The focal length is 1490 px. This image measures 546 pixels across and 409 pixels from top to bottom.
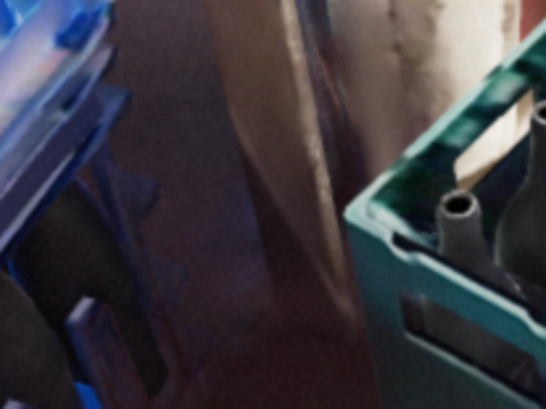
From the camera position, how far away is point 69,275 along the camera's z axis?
1061 millimetres

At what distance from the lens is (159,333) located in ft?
3.753

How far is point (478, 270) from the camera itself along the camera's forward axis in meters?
0.967

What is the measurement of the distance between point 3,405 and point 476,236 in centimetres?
33.2

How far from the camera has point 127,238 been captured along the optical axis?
1.072 meters

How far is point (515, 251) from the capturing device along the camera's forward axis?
1052 mm

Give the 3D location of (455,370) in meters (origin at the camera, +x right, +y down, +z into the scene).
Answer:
(0.117, 0.108, 0.964)

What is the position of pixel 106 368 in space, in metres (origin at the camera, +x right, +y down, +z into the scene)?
(-0.113, 0.113, 1.068)

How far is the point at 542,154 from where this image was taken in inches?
39.38

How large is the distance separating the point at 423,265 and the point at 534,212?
156 millimetres

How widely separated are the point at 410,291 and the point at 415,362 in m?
0.075

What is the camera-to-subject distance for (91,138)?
39.46 inches

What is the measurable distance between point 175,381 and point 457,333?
0.275 meters

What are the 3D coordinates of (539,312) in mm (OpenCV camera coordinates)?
(154, 63, 859)

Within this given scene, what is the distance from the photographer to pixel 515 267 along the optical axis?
1.056m

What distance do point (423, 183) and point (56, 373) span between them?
0.280m

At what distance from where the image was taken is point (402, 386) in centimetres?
103.2
